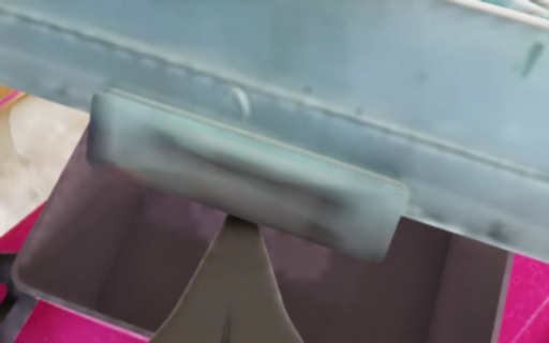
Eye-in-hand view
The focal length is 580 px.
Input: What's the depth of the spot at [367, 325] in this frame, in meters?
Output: 0.241
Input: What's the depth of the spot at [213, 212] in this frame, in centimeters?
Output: 25.9
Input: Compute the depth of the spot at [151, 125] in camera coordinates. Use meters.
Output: 0.100
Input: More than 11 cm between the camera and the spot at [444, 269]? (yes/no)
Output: yes
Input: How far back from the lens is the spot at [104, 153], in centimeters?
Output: 10.4
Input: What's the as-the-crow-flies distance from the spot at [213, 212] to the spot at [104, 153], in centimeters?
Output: 15.7
